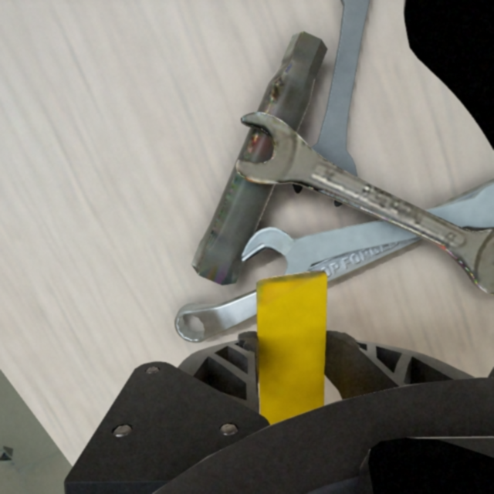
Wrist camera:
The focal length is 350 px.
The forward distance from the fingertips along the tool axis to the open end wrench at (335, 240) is 4.5 cm.
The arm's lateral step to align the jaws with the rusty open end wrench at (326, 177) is 2.0 cm to the right.
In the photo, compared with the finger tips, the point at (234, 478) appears lower.
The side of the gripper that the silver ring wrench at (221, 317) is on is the left.
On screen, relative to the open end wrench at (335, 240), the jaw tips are lower.
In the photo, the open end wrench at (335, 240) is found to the right of the gripper.
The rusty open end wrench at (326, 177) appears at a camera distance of 15.7 cm.
